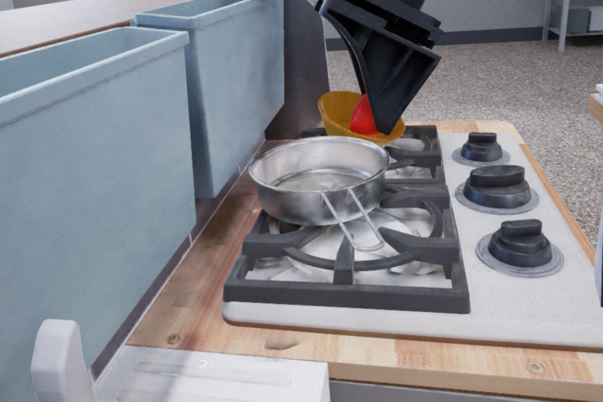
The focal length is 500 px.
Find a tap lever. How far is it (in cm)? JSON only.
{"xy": [62, 352], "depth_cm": 13.0}
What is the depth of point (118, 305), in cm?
22.0
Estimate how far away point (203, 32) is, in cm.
29.8
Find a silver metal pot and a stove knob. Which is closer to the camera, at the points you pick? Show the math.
Silver metal pot: pixel (349, 170), depth ≈ 38.9 cm
Stove knob: pixel (527, 248), depth ≈ 29.2 cm
Compare the depths: 29.2 < 38.9
Closer: stove knob
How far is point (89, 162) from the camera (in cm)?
19.1
